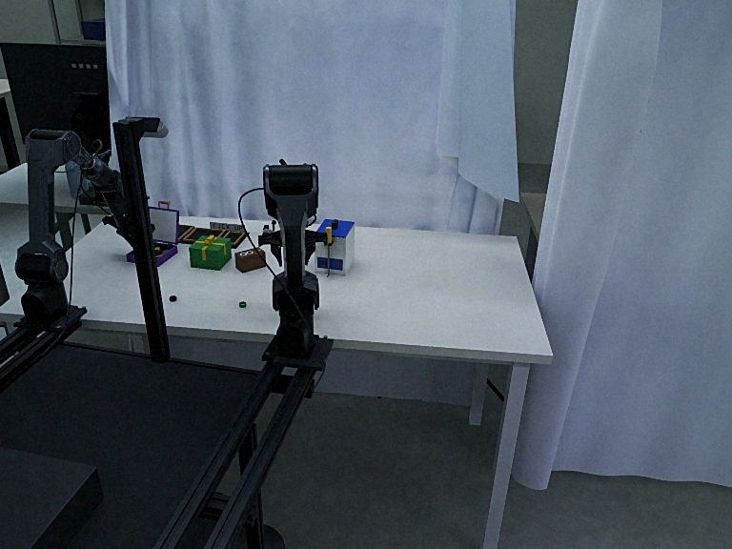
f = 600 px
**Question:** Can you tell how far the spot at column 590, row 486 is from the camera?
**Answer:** approximately 2.03 metres

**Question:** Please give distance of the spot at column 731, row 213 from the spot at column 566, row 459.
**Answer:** approximately 0.93 metres

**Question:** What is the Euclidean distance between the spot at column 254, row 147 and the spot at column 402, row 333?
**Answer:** approximately 0.87 metres

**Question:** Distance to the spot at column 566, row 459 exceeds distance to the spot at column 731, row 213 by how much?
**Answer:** approximately 0.42 metres

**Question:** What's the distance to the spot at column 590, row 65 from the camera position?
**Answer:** approximately 1.36 metres

